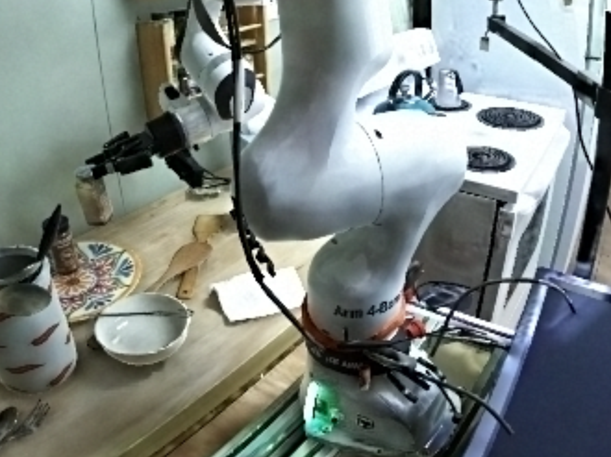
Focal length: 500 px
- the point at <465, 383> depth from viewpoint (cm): 72.2
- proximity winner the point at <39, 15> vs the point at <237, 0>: point at <237, 0>
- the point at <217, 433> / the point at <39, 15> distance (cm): 79.1
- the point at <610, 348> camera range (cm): 53.6
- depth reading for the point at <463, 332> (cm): 79.3
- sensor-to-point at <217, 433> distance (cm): 66.7
